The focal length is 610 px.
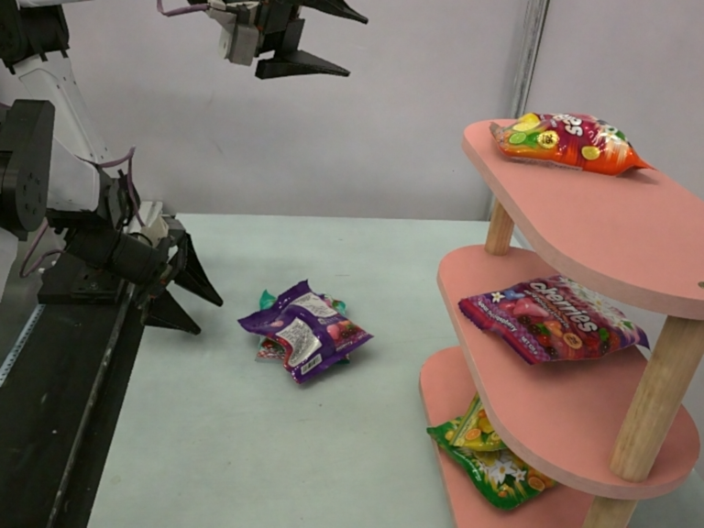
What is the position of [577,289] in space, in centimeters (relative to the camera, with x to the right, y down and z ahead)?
(24.2, 2.7, 65.8)

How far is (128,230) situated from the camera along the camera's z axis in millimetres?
1191

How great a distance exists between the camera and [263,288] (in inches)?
40.67

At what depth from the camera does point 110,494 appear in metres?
0.648

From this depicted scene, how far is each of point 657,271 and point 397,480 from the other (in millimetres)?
407

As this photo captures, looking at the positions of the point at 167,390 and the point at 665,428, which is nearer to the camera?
the point at 665,428

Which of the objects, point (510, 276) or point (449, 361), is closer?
point (510, 276)

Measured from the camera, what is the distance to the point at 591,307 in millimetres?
624

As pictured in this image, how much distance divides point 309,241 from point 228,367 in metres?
0.408

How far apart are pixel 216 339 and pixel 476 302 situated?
0.418 m

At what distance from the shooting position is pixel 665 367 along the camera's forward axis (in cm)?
42.1

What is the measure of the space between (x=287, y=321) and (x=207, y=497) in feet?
0.914

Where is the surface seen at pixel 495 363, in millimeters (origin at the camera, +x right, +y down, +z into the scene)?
(138, 95, 586)

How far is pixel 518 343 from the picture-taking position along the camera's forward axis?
57.5 centimetres

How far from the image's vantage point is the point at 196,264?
86.2cm

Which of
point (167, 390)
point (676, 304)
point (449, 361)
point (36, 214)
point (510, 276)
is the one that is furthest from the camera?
point (449, 361)

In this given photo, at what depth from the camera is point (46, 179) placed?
545 millimetres
